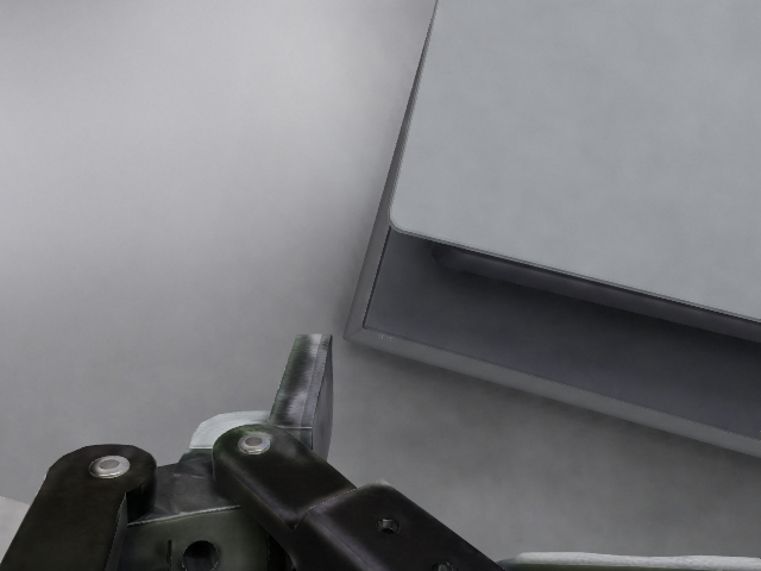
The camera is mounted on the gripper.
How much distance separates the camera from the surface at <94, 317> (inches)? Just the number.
15

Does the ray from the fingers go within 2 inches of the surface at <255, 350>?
no

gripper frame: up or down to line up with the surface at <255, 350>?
down

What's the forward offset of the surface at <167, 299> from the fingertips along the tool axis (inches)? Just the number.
7

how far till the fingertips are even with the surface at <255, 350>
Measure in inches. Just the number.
7

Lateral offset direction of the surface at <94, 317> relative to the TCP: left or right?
left

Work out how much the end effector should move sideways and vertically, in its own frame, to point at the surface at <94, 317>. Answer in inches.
left 7 and down 3

